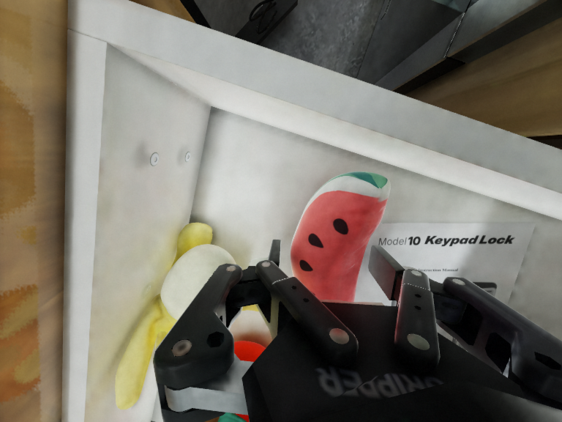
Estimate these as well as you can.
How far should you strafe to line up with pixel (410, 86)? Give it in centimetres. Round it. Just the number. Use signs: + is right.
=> 16
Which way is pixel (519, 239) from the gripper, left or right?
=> right
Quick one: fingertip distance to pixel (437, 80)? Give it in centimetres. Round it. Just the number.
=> 29
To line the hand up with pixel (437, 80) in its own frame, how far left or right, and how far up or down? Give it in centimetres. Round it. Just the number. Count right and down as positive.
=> (17, -17)
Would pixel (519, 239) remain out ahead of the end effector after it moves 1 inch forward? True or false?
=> False.
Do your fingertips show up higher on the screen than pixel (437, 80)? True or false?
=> False.
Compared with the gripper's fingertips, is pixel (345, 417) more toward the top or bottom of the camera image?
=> Bottom.
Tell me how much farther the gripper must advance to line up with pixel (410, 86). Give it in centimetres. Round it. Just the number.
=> 20
